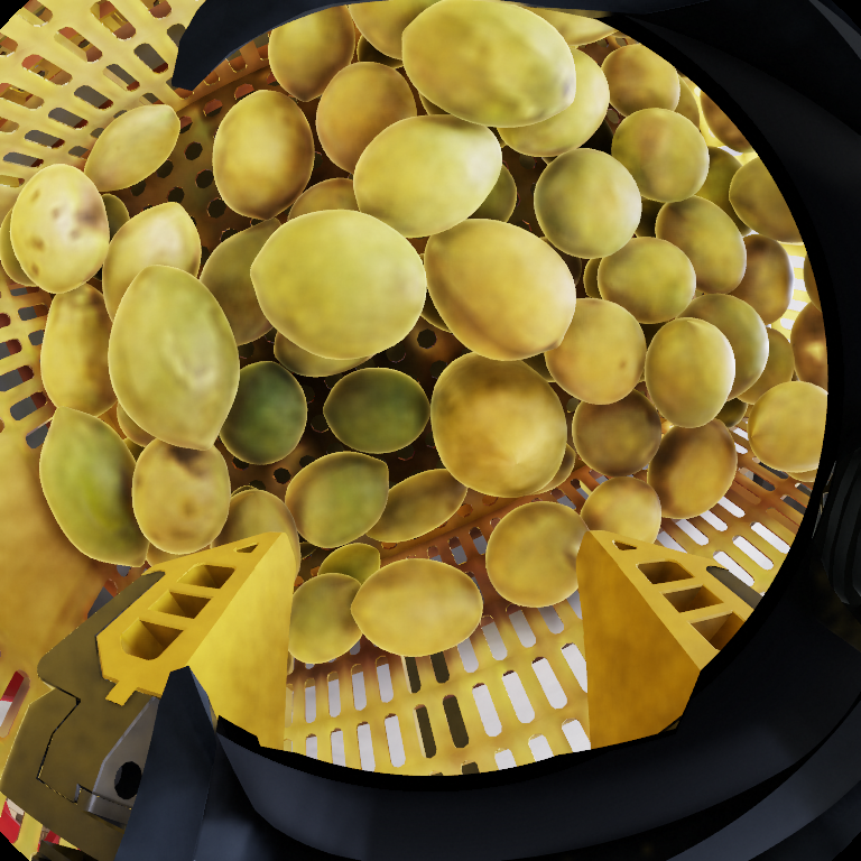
If the end effector travels 6.3 centimetres straight along where it's pointed, does it stop short of the surface at (338,331)? Return a boolean. Answer: false
How far ahead of the fingertips is the large fruit @ (526,433), measured along the gripper's pointing direction, in cm? Round it. Answer: Only counting the approach direction, the large fruit @ (526,433) is forward of the fingertip plane by 7 centimetres.
My fingers vs the large fruit @ (526,433): how far apart, left to right, in cm? Round it. Answer: The lateral move that lines the hand up with the large fruit @ (526,433) is 4 centimetres right.
Looking at the gripper, is the lemon @ (520,83) off to its left or its right? Answer: Relative to my fingers, the lemon @ (520,83) is on my right.
Along the gripper's forward direction, how far do the fingertips have left to the lemon @ (520,83), in cm? Round it. Answer: Along the tool axis, the lemon @ (520,83) sits beyond the tool tip by 6 centimetres.
